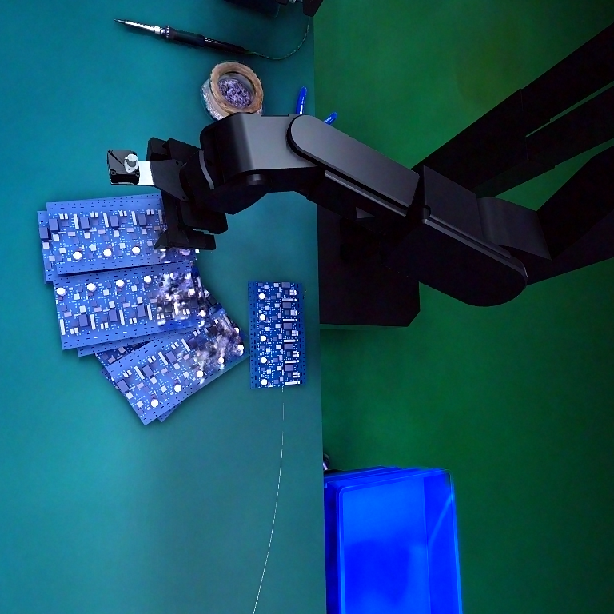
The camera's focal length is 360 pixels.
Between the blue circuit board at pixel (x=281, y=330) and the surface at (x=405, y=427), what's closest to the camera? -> blue circuit board at pixel (x=281, y=330)
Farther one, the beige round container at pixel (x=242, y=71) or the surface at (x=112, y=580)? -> beige round container at pixel (x=242, y=71)
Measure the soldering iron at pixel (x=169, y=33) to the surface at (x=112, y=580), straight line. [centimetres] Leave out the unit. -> 87.2
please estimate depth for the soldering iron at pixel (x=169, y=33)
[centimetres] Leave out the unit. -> 62.9
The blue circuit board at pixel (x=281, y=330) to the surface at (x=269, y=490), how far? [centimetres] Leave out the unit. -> 27.2
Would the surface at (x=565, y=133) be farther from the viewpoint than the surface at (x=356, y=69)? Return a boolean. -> False
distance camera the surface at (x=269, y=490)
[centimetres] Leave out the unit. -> 61.1
